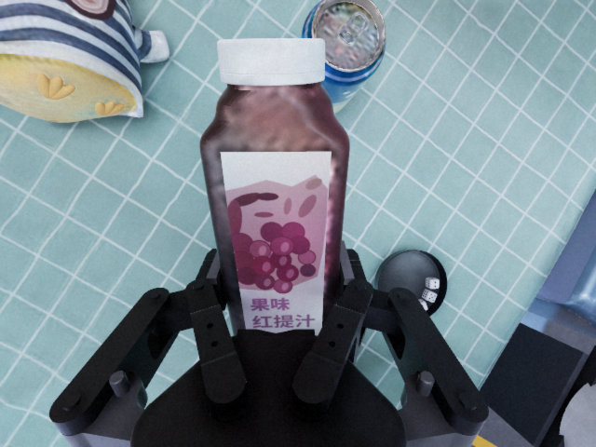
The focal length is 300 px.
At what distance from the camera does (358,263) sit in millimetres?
166

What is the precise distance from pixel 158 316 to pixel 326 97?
0.371 ft

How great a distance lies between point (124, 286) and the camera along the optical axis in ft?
1.03

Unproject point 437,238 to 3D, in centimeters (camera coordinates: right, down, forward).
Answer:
(16.3, 1.8, 35.6)

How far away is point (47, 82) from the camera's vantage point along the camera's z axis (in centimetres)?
20.4

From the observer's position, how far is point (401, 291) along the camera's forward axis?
137 mm

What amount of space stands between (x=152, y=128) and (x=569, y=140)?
1.569 feet

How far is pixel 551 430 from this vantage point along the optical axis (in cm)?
39.7

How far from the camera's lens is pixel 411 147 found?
34.4cm

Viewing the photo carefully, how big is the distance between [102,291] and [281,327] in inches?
9.48

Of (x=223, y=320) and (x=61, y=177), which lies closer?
(x=223, y=320)

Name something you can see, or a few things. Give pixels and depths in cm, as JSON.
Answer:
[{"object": "dark reddish-brown juice bottle", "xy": [269, 189], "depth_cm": 12.3}]

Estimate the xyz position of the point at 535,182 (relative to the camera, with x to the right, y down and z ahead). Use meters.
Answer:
(0.285, -0.050, 0.364)

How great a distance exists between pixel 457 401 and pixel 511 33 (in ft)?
1.39

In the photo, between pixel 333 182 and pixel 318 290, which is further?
pixel 318 290

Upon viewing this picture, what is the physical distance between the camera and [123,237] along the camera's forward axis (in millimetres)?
312

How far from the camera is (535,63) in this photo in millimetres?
356

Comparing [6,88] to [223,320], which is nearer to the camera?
[223,320]
